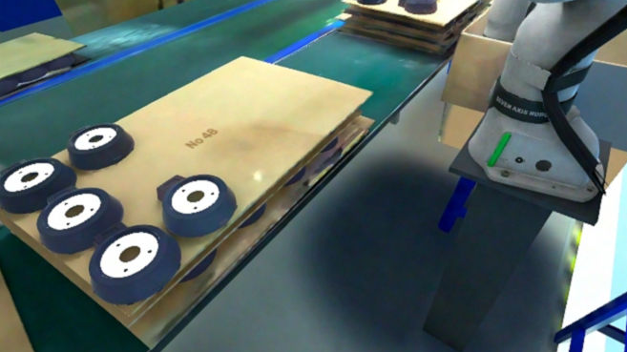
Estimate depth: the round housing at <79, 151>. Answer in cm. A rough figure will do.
Approx. 53 cm.
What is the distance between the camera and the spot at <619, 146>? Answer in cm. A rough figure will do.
Approx. 80 cm.
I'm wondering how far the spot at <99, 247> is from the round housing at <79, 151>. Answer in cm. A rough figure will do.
Approx. 21 cm.
